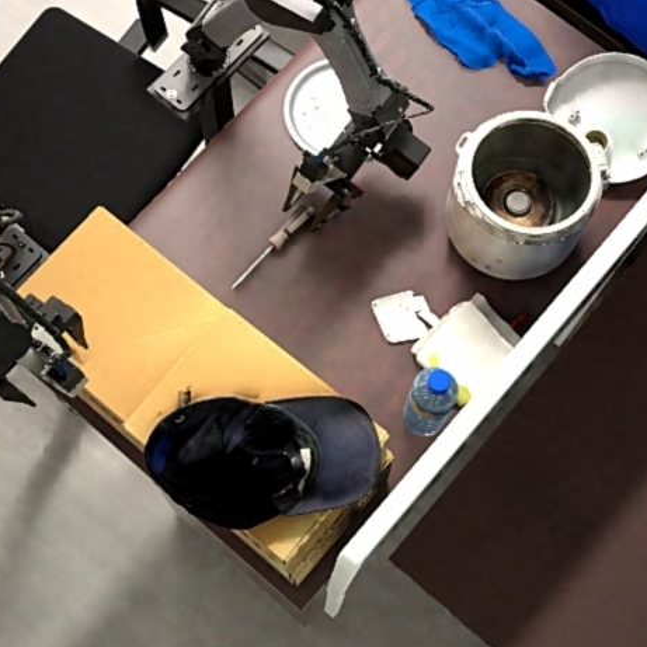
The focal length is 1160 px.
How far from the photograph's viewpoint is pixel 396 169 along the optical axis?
1774mm

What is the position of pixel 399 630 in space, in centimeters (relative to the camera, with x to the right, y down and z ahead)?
(15.5, 63.0, 236.7)

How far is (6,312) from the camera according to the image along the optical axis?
1250 millimetres

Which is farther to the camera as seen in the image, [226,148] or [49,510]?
[49,510]

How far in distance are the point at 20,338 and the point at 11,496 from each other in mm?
1279

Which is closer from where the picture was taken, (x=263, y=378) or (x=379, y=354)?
(x=263, y=378)

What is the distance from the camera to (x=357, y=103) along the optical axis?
1654 mm

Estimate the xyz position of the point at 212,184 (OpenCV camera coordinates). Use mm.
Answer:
(-178, -223, 1858)

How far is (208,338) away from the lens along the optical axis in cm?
151.6

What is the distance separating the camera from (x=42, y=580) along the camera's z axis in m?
2.39

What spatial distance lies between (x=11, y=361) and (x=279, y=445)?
0.37 meters

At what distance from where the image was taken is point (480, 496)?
171.1 centimetres

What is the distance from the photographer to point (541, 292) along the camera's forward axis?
5.937 feet

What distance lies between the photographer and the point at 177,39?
109.42 inches

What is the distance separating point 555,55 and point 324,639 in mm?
1232

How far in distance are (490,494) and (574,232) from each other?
1.322 feet
